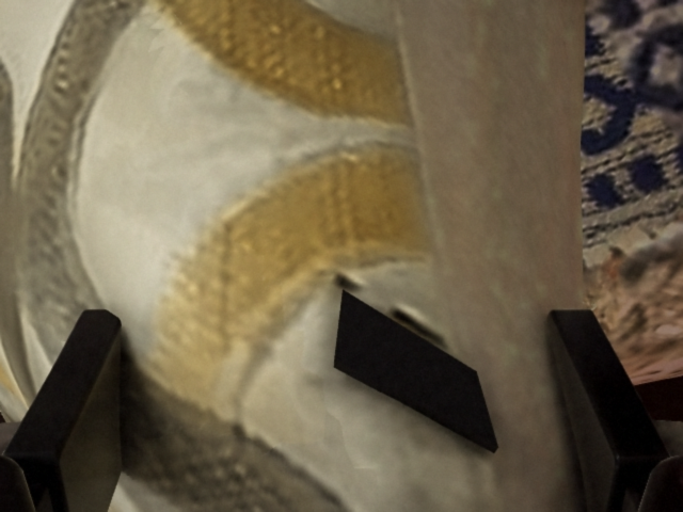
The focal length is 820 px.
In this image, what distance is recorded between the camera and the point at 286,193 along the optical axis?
0.397 ft

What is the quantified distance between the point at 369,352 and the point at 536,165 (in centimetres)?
7.2

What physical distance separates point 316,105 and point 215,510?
0.209ft

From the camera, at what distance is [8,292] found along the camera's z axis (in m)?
0.16

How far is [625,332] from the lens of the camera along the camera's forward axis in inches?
15.95

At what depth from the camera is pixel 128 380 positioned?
12.4 centimetres

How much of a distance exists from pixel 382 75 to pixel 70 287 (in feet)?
0.21

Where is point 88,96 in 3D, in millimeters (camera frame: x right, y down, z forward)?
(-45, -28, 146)

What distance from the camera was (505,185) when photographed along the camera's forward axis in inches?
5.64

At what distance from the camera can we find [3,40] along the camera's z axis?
0.566 ft

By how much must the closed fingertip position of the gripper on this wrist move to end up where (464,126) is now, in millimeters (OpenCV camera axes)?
(22, -36, 1)

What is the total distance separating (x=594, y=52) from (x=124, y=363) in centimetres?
32.3

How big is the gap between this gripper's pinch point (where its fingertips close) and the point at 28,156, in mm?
67

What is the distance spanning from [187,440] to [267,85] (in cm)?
5.7

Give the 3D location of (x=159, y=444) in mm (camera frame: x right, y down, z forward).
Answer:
(-26, 27, 119)

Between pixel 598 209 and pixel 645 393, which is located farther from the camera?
pixel 645 393

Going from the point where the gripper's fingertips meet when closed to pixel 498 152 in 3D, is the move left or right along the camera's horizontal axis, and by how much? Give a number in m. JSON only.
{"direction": "right", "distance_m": 0.029}

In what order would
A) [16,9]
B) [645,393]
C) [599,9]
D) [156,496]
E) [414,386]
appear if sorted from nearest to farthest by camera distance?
[414,386] → [156,496] → [16,9] → [599,9] → [645,393]

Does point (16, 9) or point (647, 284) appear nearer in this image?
point (16, 9)

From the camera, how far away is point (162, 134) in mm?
134

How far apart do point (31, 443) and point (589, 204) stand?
1.117 feet

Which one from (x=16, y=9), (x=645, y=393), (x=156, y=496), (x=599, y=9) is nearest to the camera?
(x=156, y=496)

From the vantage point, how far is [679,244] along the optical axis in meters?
0.38

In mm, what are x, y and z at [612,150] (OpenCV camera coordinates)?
(129, -50, 391)

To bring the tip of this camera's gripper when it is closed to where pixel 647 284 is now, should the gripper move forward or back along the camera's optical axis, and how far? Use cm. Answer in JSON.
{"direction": "forward", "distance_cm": 25.0}

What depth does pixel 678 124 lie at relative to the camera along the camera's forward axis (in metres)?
0.38

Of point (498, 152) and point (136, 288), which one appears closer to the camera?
point (136, 288)
